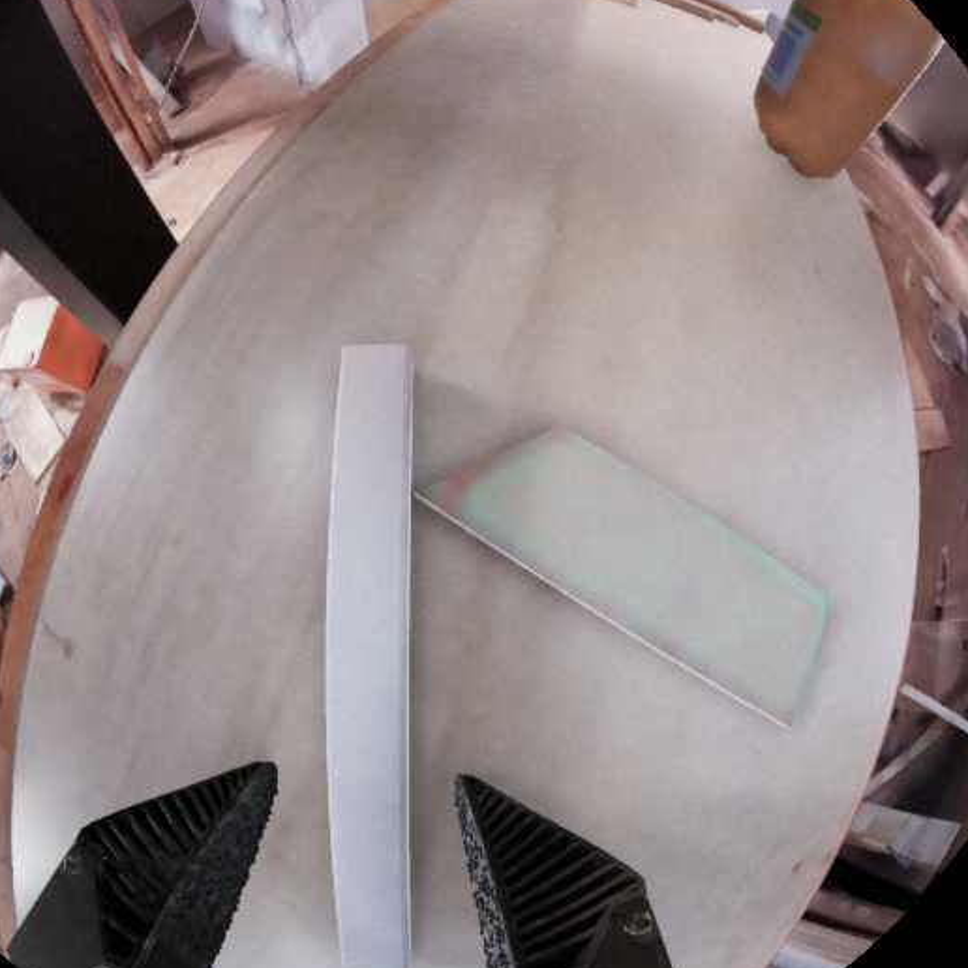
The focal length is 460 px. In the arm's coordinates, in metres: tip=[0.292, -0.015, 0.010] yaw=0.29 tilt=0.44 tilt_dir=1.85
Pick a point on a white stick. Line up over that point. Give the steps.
White stick: at (359, 436)
Where the gripper would land: (369, 765)
Offset right in the picture ≈ -0.003 m
Offset up in the picture ≈ 0.091 m
Picture right, in the arm's axes = (cos(yaw), sin(yaw)) = (cos(0.29), sin(0.29)) = (0.958, 0.286)
Picture up, in the arm's axes = (-sin(yaw), cos(yaw)) = (-0.286, 0.958)
Move = offset right × picture right + offset up × picture up = -0.003 × (0.958, 0.286) + 0.091 × (-0.286, 0.958) = (-0.029, 0.086) m
New position = tip + move = (0.292, -0.015) + (-0.029, 0.086) = (0.263, 0.071) m
Length of the move = √((-0.029)² + 0.086²) = 0.091 m
Lined up to begin with (within 0.02 m)? 0.091 ≥ 0.02, so no
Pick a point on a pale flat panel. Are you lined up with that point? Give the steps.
Pale flat panel: at (597, 548)
Where the gripper would land: (369, 765)
Offset right in the picture ≈ 0.066 m
Offset up in the picture ≈ 0.060 m
Picture right, in the arm's axes = (cos(yaw), sin(yaw)) = (cos(0.29), sin(0.29)) = (0.958, 0.286)
Picture up, in the arm's axes = (-sin(yaw), cos(yaw)) = (-0.286, 0.958)
Move = offset right × picture right + offset up × picture up = 0.066 × (0.958, 0.286) + 0.060 × (-0.286, 0.958) = (0.046, 0.076) m
New position = tip + move = (0.292, -0.015) + (0.046, 0.076) = (0.338, 0.061) m
Length of the move = √(0.046² + 0.076²) = 0.089 m
Lined up (within 0.02 m)? 0.089 ≥ 0.02, so no
